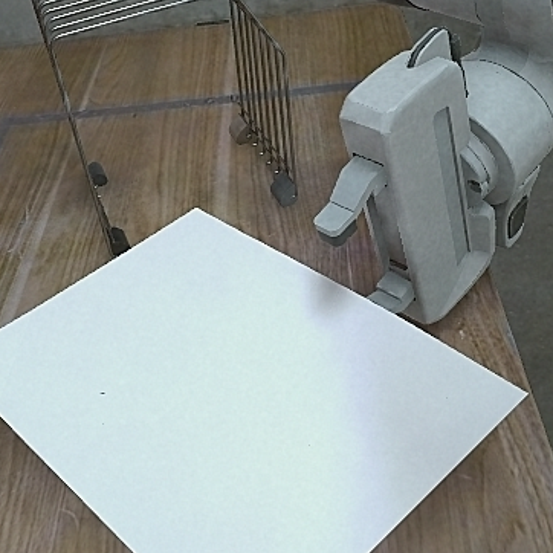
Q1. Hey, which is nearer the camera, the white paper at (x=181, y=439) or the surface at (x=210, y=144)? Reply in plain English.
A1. The white paper at (x=181, y=439) sits closer.

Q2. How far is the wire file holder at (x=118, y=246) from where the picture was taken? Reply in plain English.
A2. The camera is 72.0 cm from the wire file holder at (x=118, y=246).

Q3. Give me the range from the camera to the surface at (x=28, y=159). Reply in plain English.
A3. Roughly 87.6 cm from the viewpoint.

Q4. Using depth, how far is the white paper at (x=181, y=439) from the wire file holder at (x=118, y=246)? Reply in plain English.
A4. Roughly 29.6 cm in a straight line.

